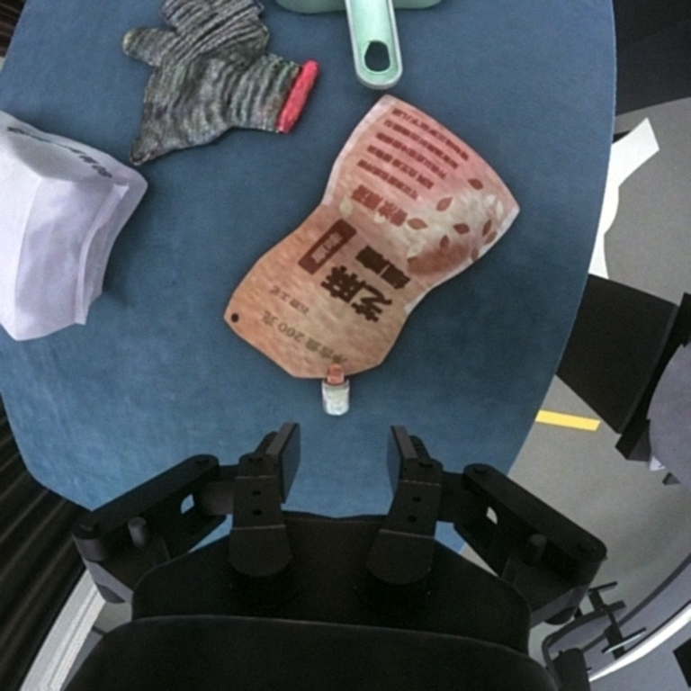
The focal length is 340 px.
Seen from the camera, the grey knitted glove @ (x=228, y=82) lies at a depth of fifteen centimetres.
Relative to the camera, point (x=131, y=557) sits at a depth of six centimetres.
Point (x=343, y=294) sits nineteen centimetres from the camera.
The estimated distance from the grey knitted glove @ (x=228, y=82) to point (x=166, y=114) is four centimetres.
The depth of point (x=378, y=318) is twenty-one centimetres.
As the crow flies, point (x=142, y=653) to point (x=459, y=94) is twenty-six centimetres.
